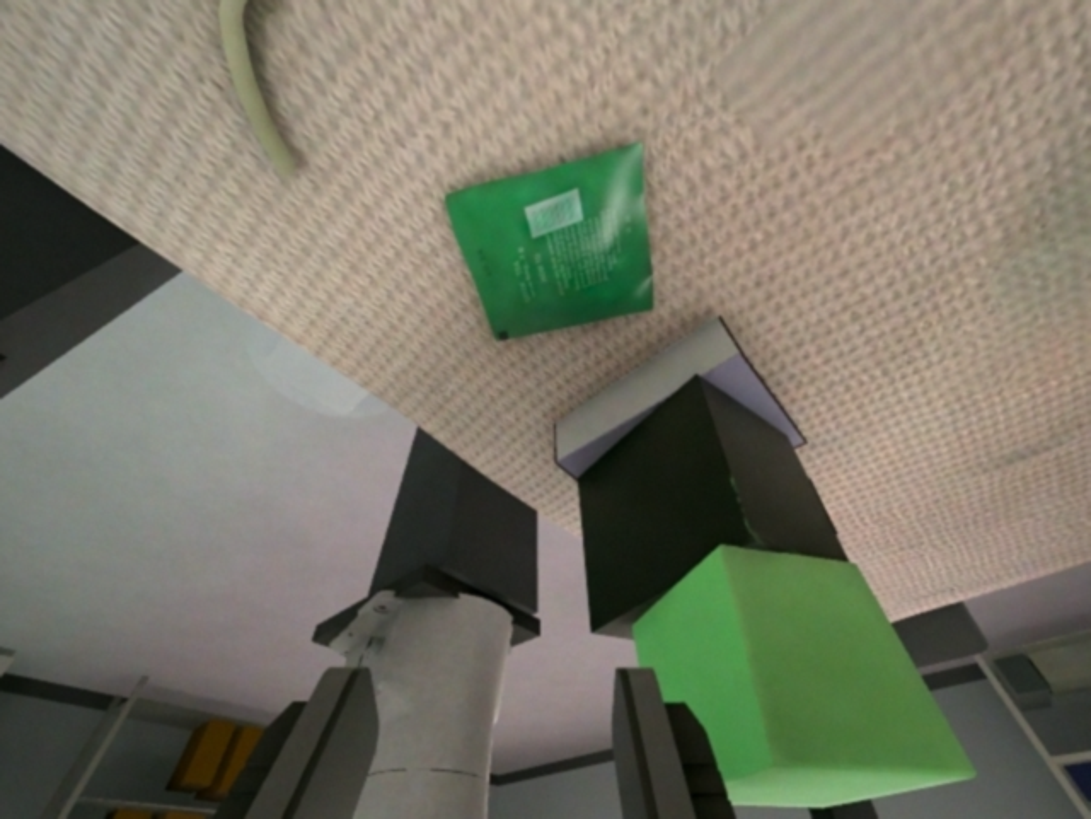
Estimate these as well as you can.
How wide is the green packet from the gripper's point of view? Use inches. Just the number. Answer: 3.7
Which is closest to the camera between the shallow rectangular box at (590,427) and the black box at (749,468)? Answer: black box
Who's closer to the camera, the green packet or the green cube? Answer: green cube
